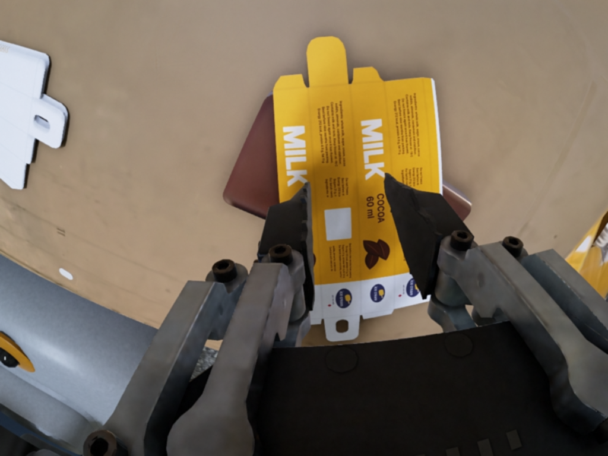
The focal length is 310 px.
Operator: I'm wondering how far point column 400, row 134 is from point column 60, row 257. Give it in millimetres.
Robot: Approximately 349 millimetres.
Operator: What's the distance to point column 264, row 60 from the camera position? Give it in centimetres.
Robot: Close to 16.8 centimetres.
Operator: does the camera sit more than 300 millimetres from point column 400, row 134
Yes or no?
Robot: No.
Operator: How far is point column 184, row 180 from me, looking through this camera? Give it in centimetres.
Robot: It's about 21.7 centimetres away.
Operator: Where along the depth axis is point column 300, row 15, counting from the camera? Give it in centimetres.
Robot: Looks like 15.1 centimetres.
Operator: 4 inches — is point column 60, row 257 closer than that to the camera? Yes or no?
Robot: No.
